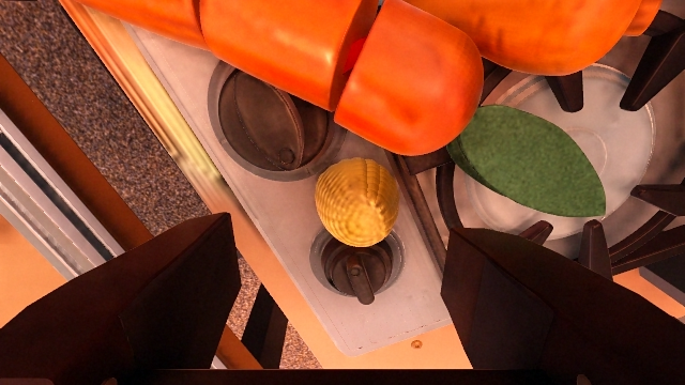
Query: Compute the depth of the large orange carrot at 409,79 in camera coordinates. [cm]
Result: 7.3
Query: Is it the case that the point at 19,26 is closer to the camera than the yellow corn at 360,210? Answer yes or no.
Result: no
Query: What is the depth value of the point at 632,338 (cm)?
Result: 3.4
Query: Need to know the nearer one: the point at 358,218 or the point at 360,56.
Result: point at 360,56
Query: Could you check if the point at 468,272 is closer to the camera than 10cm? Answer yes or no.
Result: yes
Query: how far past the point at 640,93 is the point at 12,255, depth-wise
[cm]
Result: 6.9
